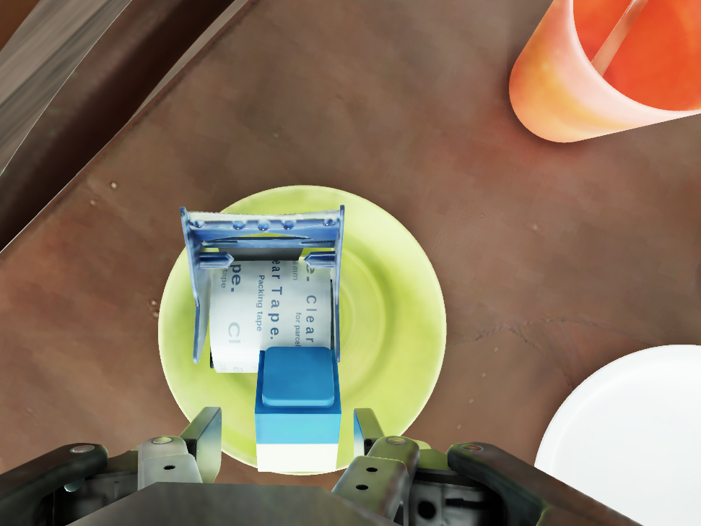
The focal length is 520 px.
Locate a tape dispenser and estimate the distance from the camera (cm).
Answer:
(272, 295), 21.0 cm

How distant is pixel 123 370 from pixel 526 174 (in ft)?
0.752

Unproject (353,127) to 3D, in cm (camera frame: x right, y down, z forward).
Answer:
(0.1, -7.0, 26.6)

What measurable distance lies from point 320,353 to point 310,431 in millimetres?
30

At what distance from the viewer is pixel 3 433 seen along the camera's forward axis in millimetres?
250

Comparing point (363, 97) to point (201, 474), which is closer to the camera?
point (201, 474)

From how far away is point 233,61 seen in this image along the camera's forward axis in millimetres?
261

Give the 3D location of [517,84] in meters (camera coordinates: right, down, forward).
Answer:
(0.079, -0.085, 0.252)

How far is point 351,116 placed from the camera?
0.266 metres

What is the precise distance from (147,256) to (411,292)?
13.3 centimetres

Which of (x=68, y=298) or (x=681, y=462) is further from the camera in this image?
(x=681, y=462)

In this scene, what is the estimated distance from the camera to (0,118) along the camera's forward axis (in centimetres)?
96.5

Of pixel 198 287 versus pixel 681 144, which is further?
pixel 681 144

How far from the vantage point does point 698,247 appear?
0.280 m

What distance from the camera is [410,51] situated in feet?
0.881

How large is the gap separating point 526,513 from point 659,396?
0.667 feet

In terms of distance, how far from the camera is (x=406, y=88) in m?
0.268

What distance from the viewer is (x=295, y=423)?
19.1 cm
